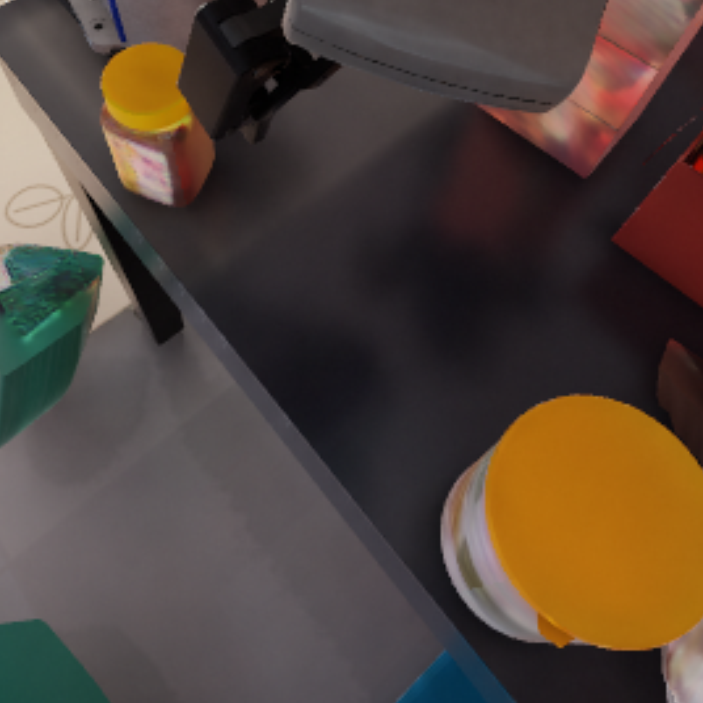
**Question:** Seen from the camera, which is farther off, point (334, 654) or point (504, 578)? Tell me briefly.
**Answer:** Point (334, 654) sits farther back.

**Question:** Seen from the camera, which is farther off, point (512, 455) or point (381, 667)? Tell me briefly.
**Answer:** Point (381, 667) sits farther back.

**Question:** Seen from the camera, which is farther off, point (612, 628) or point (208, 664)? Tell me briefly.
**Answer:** Point (208, 664) sits farther back.

